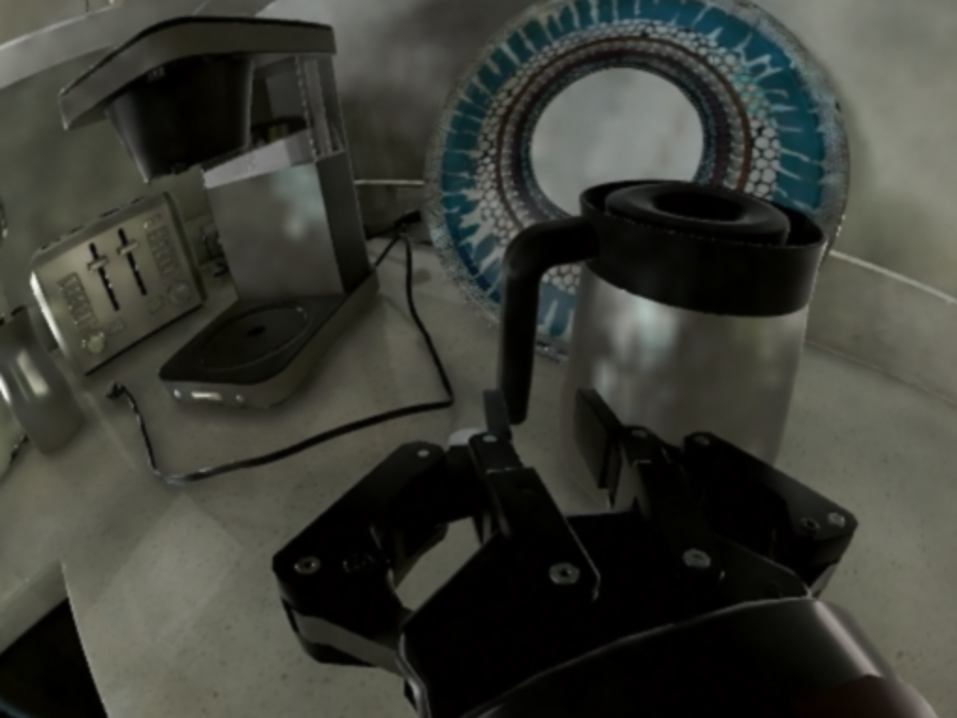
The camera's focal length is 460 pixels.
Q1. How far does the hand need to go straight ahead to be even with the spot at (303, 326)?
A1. 0.281 metres.

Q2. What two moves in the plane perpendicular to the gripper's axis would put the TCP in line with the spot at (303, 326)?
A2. 0.183 metres left, 0.032 metres down.

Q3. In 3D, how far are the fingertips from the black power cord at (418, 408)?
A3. 0.161 metres.

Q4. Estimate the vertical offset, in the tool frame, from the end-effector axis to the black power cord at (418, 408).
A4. 0.060 metres down.

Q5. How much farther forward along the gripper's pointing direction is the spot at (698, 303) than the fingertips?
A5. 0.015 metres.

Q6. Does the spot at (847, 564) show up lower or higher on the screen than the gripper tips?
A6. Lower.

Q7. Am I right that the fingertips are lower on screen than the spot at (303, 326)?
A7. Yes.

